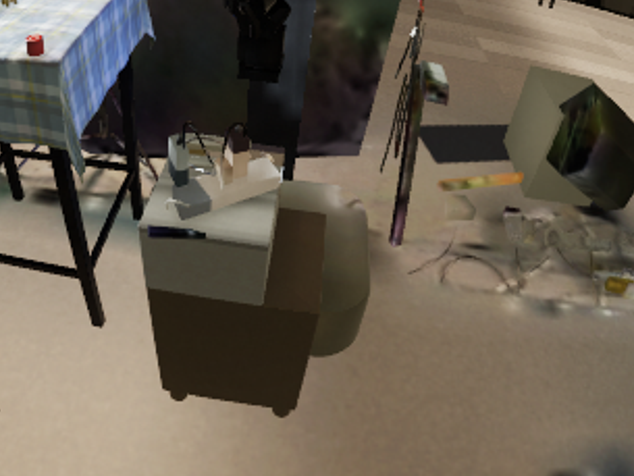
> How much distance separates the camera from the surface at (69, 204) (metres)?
1.023 m
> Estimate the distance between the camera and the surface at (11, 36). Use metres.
0.811 m
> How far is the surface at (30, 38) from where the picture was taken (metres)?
0.753 m
